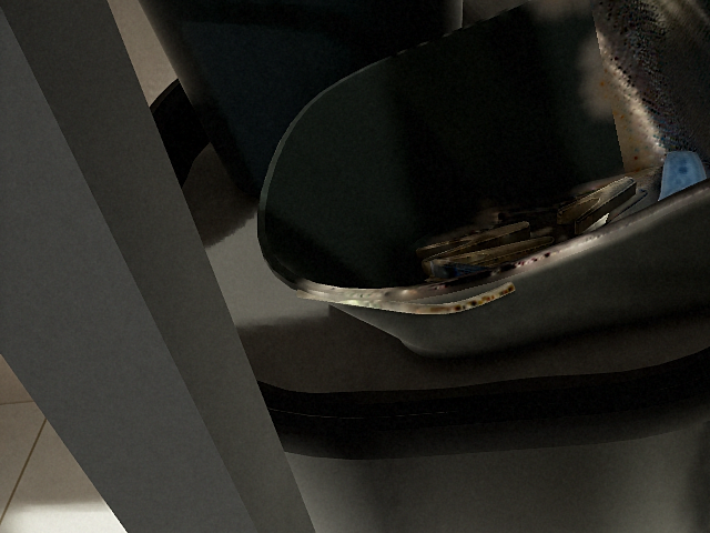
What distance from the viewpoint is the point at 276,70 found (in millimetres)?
420

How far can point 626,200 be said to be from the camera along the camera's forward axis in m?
0.42

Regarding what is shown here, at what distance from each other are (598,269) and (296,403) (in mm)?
167

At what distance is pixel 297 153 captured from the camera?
370mm

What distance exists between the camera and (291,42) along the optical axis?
40.7cm

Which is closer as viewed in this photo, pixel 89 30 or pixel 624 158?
pixel 89 30

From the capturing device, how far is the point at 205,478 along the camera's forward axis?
210 mm

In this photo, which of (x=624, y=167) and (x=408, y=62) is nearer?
(x=408, y=62)

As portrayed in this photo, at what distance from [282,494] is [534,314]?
0.14 metres

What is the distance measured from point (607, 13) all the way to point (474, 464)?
0.26 metres

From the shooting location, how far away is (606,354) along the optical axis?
14.21 inches

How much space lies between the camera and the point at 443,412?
1.159ft

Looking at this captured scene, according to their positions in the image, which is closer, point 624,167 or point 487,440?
point 487,440

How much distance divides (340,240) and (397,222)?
0.174 feet

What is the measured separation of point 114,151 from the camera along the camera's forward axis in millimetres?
158

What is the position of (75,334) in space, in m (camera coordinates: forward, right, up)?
(0.173, -0.067, -0.016)

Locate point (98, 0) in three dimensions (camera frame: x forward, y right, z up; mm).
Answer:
(158, -56, 58)

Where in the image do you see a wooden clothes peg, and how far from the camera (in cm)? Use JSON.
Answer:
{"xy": [617, 191], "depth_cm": 42.0}
